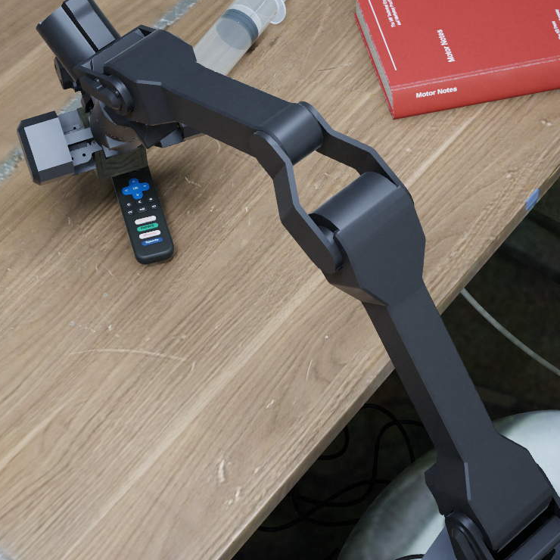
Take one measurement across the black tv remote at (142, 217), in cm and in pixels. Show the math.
Physical size ≈ 4.1 cm
Edges: (124, 223), (162, 211)
Apparent size = √((162 - 124)² + (223 - 211)²) = 40 px
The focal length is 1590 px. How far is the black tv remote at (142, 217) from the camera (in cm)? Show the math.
Distance from the camera = focal length · physical size / apparent size = 1590 · 4.1 / 40 = 163.0 cm
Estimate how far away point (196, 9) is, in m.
1.83
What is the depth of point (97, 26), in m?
1.38
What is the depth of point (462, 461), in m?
1.23
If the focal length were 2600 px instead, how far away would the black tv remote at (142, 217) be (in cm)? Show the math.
Distance from the camera = focal length · physical size / apparent size = 2600 · 4.1 / 40 = 266.5 cm
